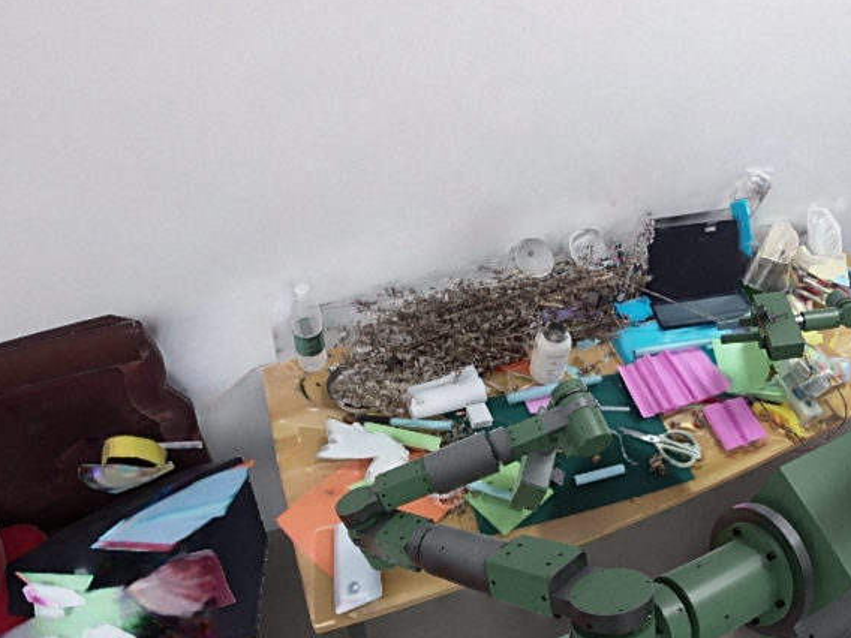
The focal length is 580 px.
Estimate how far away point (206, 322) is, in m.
1.082
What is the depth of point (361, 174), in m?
0.981
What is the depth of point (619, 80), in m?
1.010
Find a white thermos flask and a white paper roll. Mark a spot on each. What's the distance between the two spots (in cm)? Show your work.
White thermos flask: at (546, 346), depth ~ 114.9 cm
White paper roll: at (423, 405), depth ~ 112.3 cm
Difference across the image ~ 27.0 cm
Depth difference = 114.9 - 112.3 = 2.6 cm
Total distance = sqrt(difference across the image**2 + depth difference**2) = sqrt(27.0**2 + 2.6**2) = 27.1 cm
